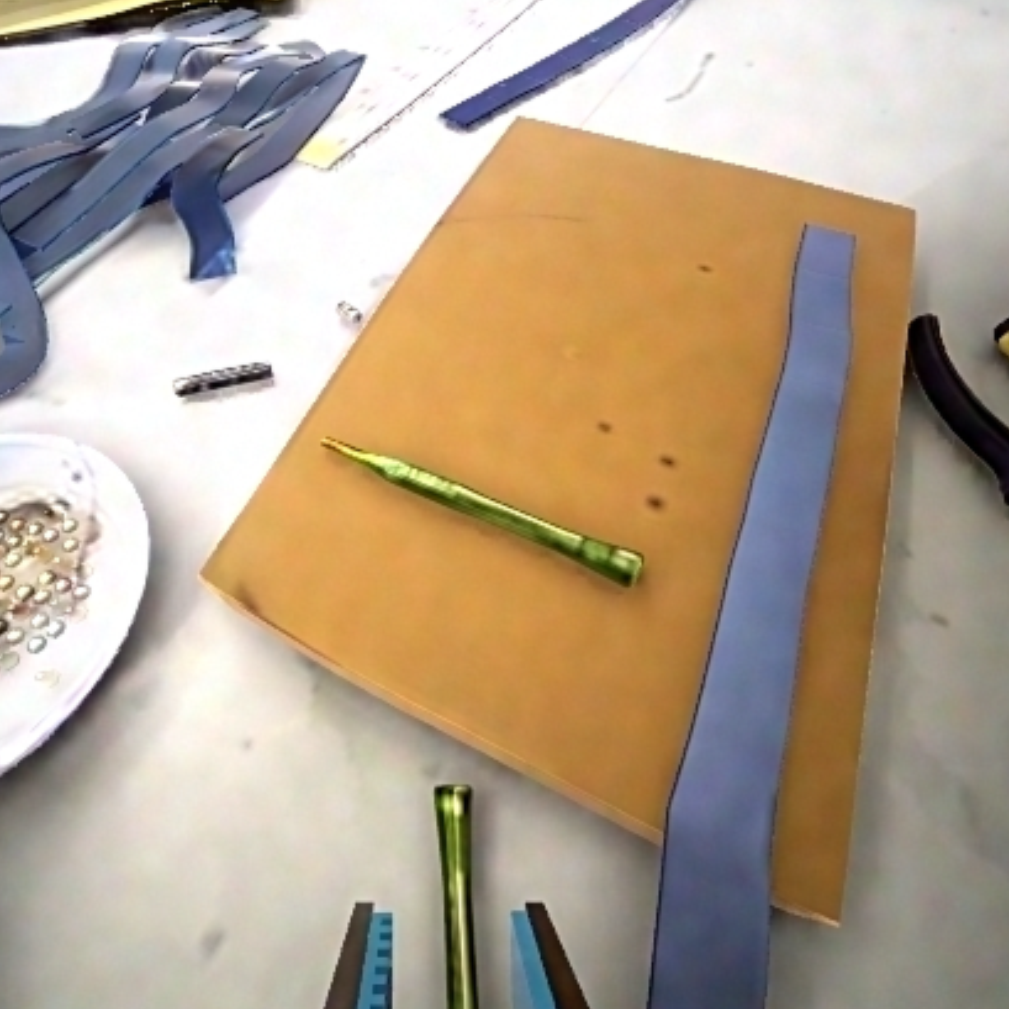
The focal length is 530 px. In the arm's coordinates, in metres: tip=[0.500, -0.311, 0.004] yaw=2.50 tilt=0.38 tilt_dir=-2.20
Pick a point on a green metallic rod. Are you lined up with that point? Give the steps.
Green metallic rod: at (462, 990)
Spot straight below the gripper: (446, 927)
Gap right in the image ≈ 0.004 m
Gap up in the image ≈ -0.010 m
Image right, in the arm's axes = (cos(yaw), sin(yaw)) = (cos(2.50), sin(2.50)) = (-0.801, 0.598)
Image up, in the arm's axes = (-sin(yaw), cos(yaw)) = (-0.598, -0.801)
Move = gap right · image right + gap up · image up = 0.004 · (-0.801, 0.598) + (-0.010) · (-0.598, -0.801) = (0.003, 0.010) m
Target = tip + move = (0.500, -0.311) + (0.003, 0.010) = (0.503, -0.301) m
Length of the move = √(0.003² + 0.010²) = 0.010 m
Lined up (within 0.02 m)? 0.010 < 0.02, so yes
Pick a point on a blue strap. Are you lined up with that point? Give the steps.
Blue strap: at (694, 909)
Spot straight below the gripper: (446, 927)
Gap right in the image ≈ 0.051 m
Gap up in the image ≈ 0.006 m
Image right, in the arm's axes = (cos(yaw), sin(yaw)) = (cos(2.50), sin(2.50)) = (-0.801, 0.598)
Image up, in the arm's axes = (-sin(yaw), cos(yaw)) = (-0.598, -0.801)
Move = gap right · image right + gap up · image up = 0.051 · (-0.801, 0.598) + 0.006 · (-0.598, -0.801) = (-0.044, 0.026) m
Target = tip + move = (0.500, -0.311) + (-0.044, 0.026) = (0.456, -0.285) m
Length of the move = √((-0.044)² + 0.026²) = 0.051 m
Lined up (within 0.02 m)? 0.051 ≥ 0.02, so no
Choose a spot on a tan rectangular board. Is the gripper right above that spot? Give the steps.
Tan rectangular board: at (608, 304)
Spot straight below the gripper: (446, 927)
Gap right in the image ≈ 0.066 m
Gap up in the image ≈ 0.192 m
Image right, in the arm's axes = (cos(yaw), sin(yaw)) = (cos(2.50), sin(2.50)) = (-0.801, 0.598)
Image up, in the arm's axes = (-sin(yaw), cos(yaw)) = (-0.598, -0.801)
Move = gap right · image right + gap up · image up = 0.066 · (-0.801, 0.598) + 0.192 · (-0.598, -0.801) = (-0.168, -0.114) m
Target = tip + move = (0.500, -0.311) + (-0.168, -0.114) = (0.332, -0.425) m
Length of the move = √((-0.168)² + (-0.114)²) = 0.203 m
Lined up (within 0.02 m)? 0.203 ≥ 0.02, so no
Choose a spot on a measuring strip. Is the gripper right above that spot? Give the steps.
Measuring strip: at (383, 112)
Spot straight below the gripper: (446, 927)
Gap right in the image ≈ -0.028 m
Gap up in the image ≈ 0.378 m
Image right, in the arm's axes = (cos(yaw), sin(yaw)) = (cos(2.50), sin(2.50)) = (-0.801, 0.598)
Image up, in the arm's axes = (-sin(yaw), cos(yaw)) = (-0.598, -0.801)
Move = gap right · image right + gap up · image up = -0.028 · (-0.801, 0.598) + 0.378 · (-0.598, -0.801) = (-0.204, -0.320) m
Target = tip + move = (0.500, -0.311) + (-0.204, -0.320) = (0.296, -0.631) m
Length of the move = √((-0.204)² + (-0.320)²) = 0.379 m
Lined up (within 0.02 m)? 0.379 ≥ 0.02, so no
